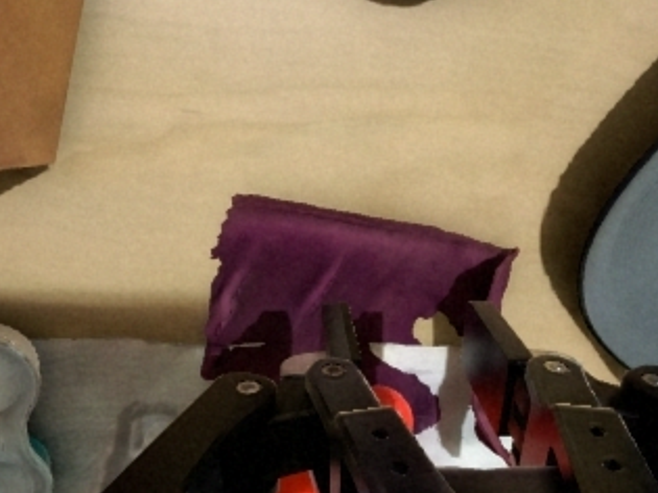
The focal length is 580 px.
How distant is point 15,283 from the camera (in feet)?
0.539

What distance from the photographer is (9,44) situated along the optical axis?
120 mm

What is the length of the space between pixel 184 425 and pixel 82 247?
0.288 feet

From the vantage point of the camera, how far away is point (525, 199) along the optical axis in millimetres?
225

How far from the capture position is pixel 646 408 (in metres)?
0.117

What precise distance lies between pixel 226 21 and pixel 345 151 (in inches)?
2.05

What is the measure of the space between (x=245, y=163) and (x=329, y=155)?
0.091ft

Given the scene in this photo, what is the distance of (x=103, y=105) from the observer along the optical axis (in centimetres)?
16.2

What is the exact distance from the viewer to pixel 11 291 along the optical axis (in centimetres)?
16.4

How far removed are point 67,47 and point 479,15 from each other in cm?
12.5

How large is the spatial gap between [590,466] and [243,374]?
0.068 meters

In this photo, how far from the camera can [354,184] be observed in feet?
0.645

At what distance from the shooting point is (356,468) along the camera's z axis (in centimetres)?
8.8

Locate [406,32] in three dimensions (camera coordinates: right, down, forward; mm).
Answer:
(23, -65, 189)

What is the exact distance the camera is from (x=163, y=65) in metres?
0.165

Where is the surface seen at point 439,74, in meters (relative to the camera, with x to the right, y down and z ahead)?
(0.035, -0.054, 0.198)

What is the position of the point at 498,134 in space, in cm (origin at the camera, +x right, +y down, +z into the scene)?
(5.9, -3.8, 21.2)
